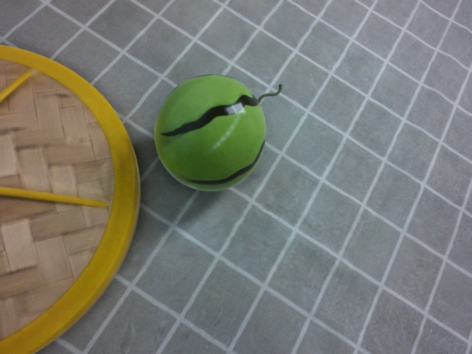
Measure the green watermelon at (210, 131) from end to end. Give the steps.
True size: about 7.2 cm
Opposite edges: (193, 188), (227, 76)
Size in the image = sqrt((227 - 193)^2 + (188 - 76)^2) = 117 px
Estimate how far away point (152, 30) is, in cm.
27.8
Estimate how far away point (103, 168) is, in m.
0.216
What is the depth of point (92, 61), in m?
0.260
